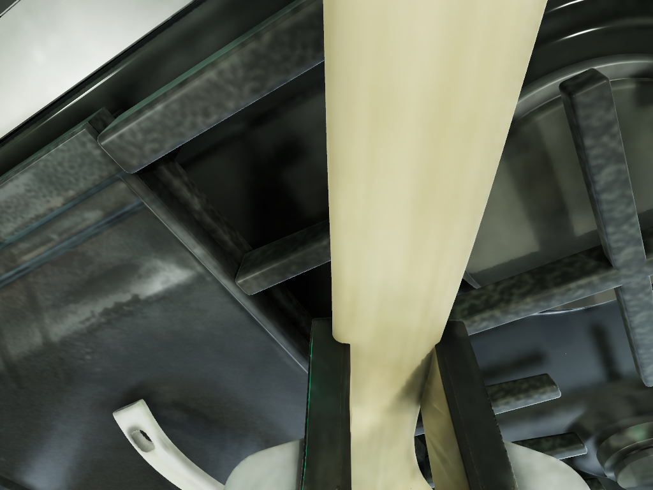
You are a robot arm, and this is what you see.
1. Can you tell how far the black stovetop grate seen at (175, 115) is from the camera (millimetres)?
Roughly 125 millimetres
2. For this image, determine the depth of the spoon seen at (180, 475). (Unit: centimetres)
Roughly 23 centimetres
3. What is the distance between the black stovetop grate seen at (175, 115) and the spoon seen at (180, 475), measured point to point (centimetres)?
Roughly 18 centimetres
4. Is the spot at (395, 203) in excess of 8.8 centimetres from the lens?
No
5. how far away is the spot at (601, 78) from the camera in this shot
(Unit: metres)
Roughly 0.12 metres
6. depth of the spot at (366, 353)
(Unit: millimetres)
Roughly 86 millimetres
